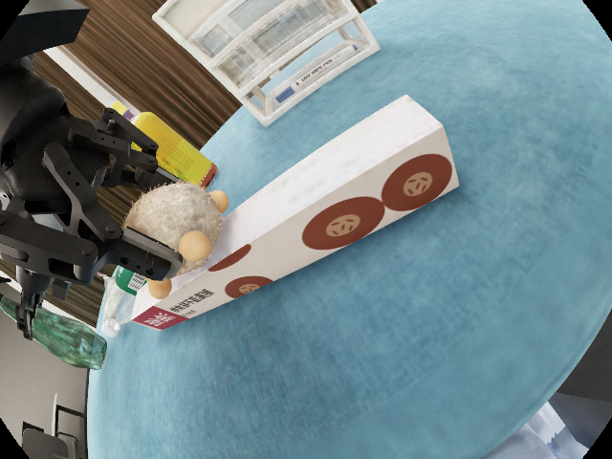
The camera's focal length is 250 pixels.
camera range to the green spray bottle at pixel 85,353 ... 289 mm.
farther object (the beige plush keychain at pixel 170,214 | the point at 207,345) ... The point at 207,345.
point-to-point distance the green spray bottle at pixel 85,353–the beige plush keychain at pixel 170,214 ... 444 mm.
the point at 514,51 distance from lens ... 128 mm.
the point at 108,226 / the point at 207,345 distance ... 130 mm.
